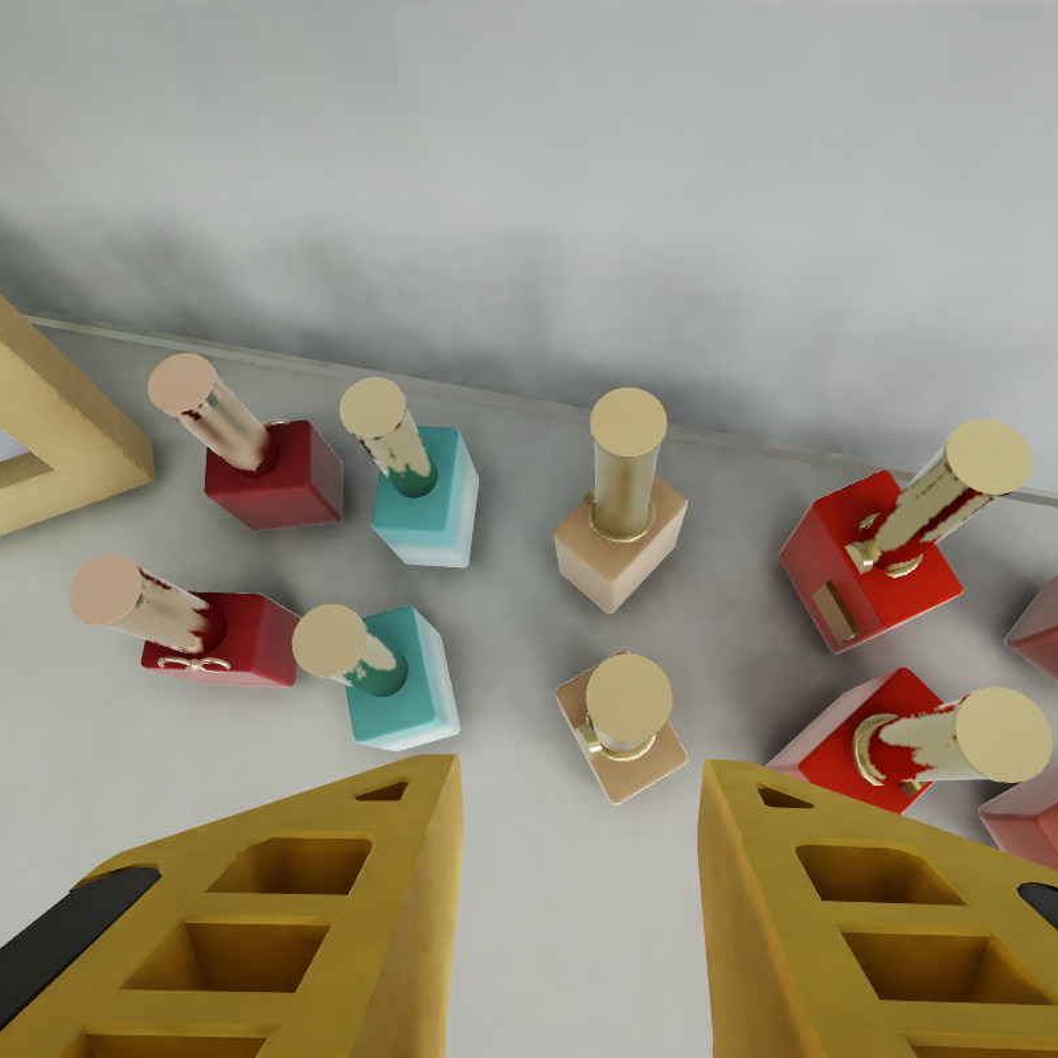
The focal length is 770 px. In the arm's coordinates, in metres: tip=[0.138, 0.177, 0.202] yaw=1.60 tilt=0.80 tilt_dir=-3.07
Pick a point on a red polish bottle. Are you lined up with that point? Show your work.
Red polish bottle: pixel (861, 601)
Where the gripper would land, going straight down: (591, 791)
Error right in the picture: about 0.066 m
Error up in the picture: about 0.047 m
Picture right, in the arm's axes = (cos(yaw), sin(yaw)) = (cos(1.60), sin(1.60)) = (-0.029, 1.000)
Picture up, in the arm's axes = (-sin(yaw), cos(yaw)) = (-1.000, -0.029)
Move = error right * picture right + error up * picture up = 0.066 * (-0.029, 1.000) + 0.047 * (-1.000, -0.029) = (-0.049, 0.065) m
Goal = tip + move = (0.138, 0.177) + (-0.049, 0.065) = (0.089, 0.242) m
Distance to move = sqrt((-0.049)^2 + 0.065^2) = 0.081 m
Lined up (within 0.02 m)? 0.081 >= 0.02, so no
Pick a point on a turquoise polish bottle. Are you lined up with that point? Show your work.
Turquoise polish bottle: pixel (446, 525)
Where the gripper would land, going straight down: (591, 791)
Error right in the picture: about -0.039 m
Error up in the picture: about 0.066 m
Picture right, in the arm's axes = (cos(yaw), sin(yaw)) = (cos(1.60), sin(1.60)) = (-0.029, 1.000)
Picture up, in the arm's axes = (-sin(yaw), cos(yaw)) = (-1.000, -0.029)
Move = error right * picture right + error up * picture up = -0.039 * (-0.029, 1.000) + 0.066 * (-1.000, -0.029) = (-0.065, -0.041) m
Goal = tip + move = (0.138, 0.177) + (-0.065, -0.041) = (0.073, 0.136) m
Distance to move = sqrt((-0.065)^2 + (-0.041)^2) = 0.077 m
Lined up (within 0.02 m)? 0.077 >= 0.02, so no
